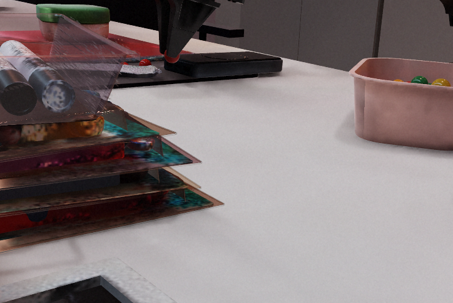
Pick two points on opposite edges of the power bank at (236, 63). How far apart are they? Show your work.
Real size ≈ 15.2 cm
Edges: (164, 67), (282, 61)
Size in pixels = √((282 - 164)² + (67 - 61)²) = 118 px
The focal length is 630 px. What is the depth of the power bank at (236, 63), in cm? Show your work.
Depth = focal length · real size / size in pixels = 630 · 15.2 / 118 = 81.2 cm
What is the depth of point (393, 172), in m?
0.448
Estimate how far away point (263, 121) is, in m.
0.571
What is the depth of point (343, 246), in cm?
32.1
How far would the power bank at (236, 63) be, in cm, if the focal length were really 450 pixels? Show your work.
Depth = focal length · real size / size in pixels = 450 · 15.2 / 118 = 58.0 cm
